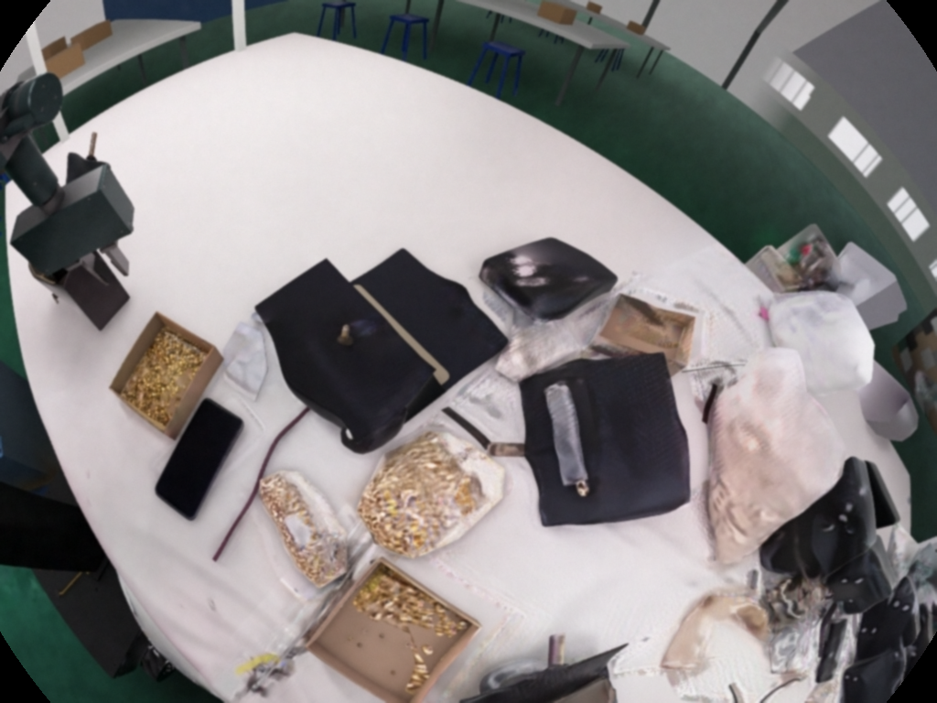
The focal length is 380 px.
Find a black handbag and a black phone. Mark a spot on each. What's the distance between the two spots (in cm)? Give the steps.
Black handbag: pixel (358, 340), depth ≈ 45.8 cm
Black phone: pixel (206, 462), depth ≈ 40.0 cm
Gap across the image ≈ 26.5 cm
Depth gap = 45.8 − 40.0 = 5.8 cm
Distance = √(gap across the image² + depth gap²) = √(26.5² + 5.8²) = 27.1 cm
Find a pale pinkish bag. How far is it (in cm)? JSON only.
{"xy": [771, 427], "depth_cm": 50.5}
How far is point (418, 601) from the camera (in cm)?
39.0
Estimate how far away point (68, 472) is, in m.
0.321
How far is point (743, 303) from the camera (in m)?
0.856
